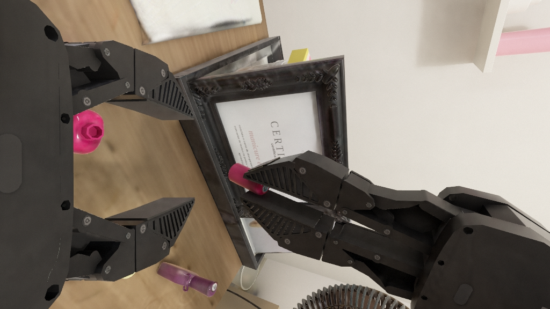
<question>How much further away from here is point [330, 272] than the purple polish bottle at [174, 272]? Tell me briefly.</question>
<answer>Approximately 1426 mm.</answer>
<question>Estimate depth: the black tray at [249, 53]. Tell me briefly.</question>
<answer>About 406 mm.</answer>
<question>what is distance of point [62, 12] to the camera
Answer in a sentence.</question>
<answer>That's 209 mm.</answer>
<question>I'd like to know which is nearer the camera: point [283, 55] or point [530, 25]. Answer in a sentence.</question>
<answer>Point [530, 25] is closest.</answer>
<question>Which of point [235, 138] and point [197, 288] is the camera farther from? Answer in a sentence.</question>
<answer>The more distant is point [235, 138].</answer>
